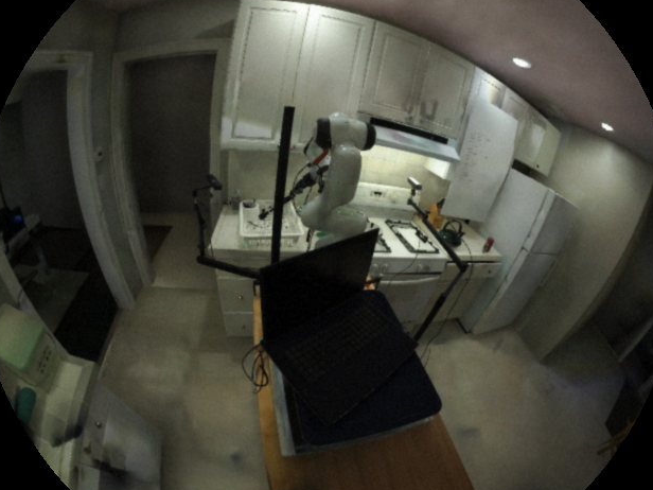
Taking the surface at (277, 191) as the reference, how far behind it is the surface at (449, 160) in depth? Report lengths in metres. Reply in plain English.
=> 0.742 metres more distance.
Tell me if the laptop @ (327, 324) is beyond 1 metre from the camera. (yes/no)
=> no
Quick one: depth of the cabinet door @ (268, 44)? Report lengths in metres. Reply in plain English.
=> Somewhere near 0.944 metres.
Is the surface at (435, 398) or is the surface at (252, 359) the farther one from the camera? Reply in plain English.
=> The surface at (252, 359), by depth.
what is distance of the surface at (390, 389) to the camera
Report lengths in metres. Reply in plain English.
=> Close to 0.552 metres.
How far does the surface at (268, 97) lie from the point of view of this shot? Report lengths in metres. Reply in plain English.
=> The camera is 1.117 metres from the surface at (268, 97).
